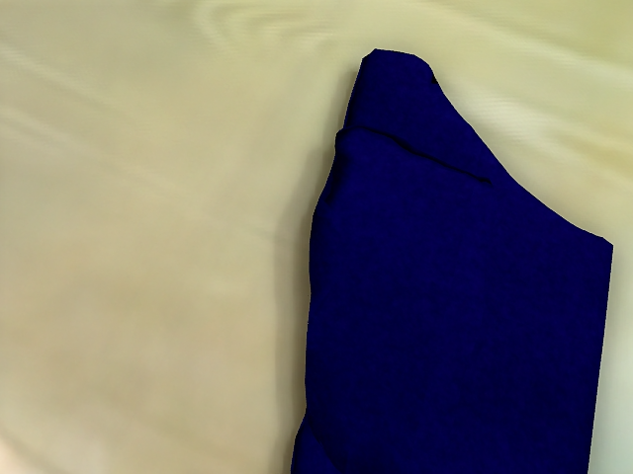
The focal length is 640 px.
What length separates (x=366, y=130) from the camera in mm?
209

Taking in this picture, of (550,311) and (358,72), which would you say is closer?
(550,311)

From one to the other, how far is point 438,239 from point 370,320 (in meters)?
0.03

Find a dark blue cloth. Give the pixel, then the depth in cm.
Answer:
(401, 275), 18.7 cm

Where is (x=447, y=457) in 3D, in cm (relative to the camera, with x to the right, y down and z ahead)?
(3.4, 5.8, 16.7)

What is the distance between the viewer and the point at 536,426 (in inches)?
6.73

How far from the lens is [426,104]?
0.707 ft

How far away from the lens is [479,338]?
181 millimetres

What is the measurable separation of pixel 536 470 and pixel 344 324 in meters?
0.06

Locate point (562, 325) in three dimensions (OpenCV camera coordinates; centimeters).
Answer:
(7.0, 2.5, 18.3)

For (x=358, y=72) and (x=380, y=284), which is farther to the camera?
(x=358, y=72)

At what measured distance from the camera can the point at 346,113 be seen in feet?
0.70

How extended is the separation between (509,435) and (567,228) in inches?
2.64

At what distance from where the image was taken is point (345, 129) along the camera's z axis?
0.684ft

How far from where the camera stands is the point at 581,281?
0.19 meters

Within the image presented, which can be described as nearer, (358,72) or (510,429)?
(510,429)

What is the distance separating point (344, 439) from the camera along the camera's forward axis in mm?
168
